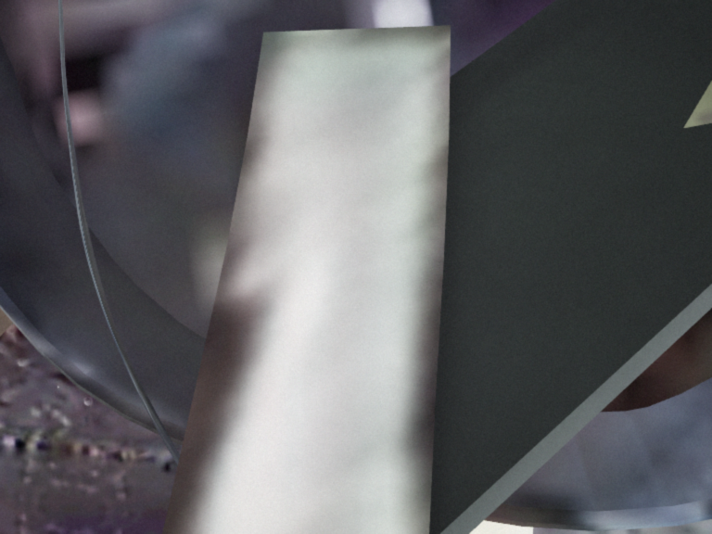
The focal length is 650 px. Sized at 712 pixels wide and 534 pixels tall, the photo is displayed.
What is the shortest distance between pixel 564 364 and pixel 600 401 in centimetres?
2.1

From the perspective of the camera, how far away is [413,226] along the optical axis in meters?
0.13

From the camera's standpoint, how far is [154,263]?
23.4 centimetres

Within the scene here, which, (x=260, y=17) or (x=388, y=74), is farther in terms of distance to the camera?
(x=260, y=17)

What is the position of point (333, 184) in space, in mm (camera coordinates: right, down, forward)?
(-5, -17, 137)

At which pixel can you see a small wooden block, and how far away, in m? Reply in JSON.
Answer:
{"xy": [353, 418], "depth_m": 0.118}

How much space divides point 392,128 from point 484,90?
0.03m

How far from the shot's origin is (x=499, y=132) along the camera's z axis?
0.505 feet

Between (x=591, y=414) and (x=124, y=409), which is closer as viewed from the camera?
(x=591, y=414)

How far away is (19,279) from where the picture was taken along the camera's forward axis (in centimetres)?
20.6

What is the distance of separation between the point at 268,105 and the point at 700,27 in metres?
0.12

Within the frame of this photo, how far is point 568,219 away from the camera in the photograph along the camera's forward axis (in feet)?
0.49

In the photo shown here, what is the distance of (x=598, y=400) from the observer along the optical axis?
145 mm

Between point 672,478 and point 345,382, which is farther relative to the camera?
point 672,478

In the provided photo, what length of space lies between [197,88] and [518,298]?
0.15 m

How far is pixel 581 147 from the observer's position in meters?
0.16

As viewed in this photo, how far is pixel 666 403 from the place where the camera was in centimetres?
20.3

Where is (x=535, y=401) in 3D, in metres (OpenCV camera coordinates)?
(0.036, 0.027, 0.131)
